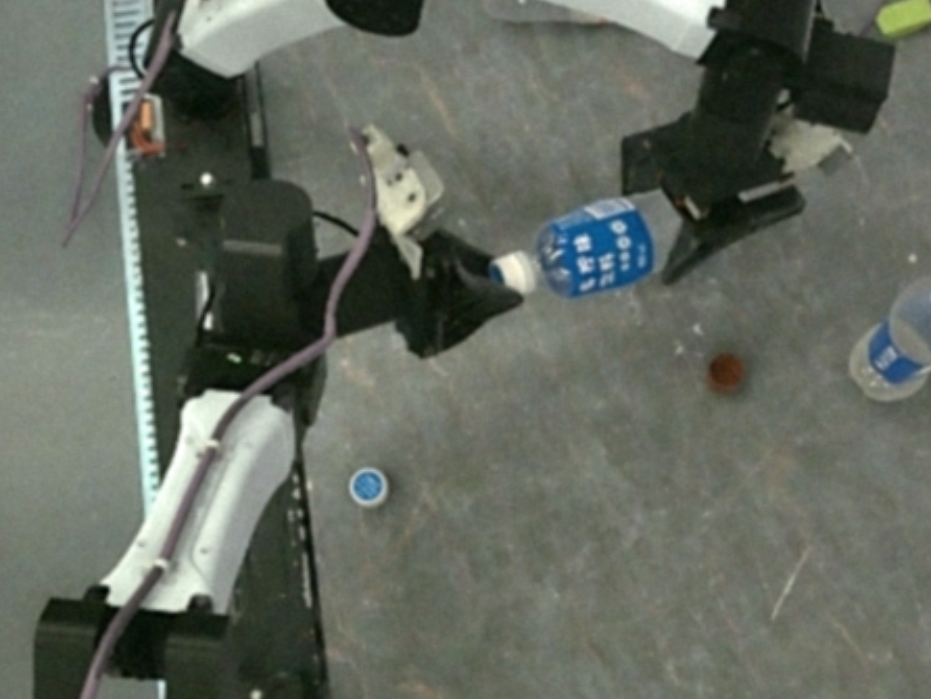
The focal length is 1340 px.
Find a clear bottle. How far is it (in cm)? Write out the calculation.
Pixel: (618, 232)
Endpoints: (586, 204), (613, 289)
Span in pixels = sqrt((613 - 586)^2 + (289 - 204)^2) = 89 px
True span ≈ 6.8 cm
Distance from the camera = focal length * true span / span in pixels = 1340 * 6.8 / 89 = 102.4 cm
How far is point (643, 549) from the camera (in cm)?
112.1
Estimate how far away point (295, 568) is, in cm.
110.7
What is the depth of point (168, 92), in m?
1.074
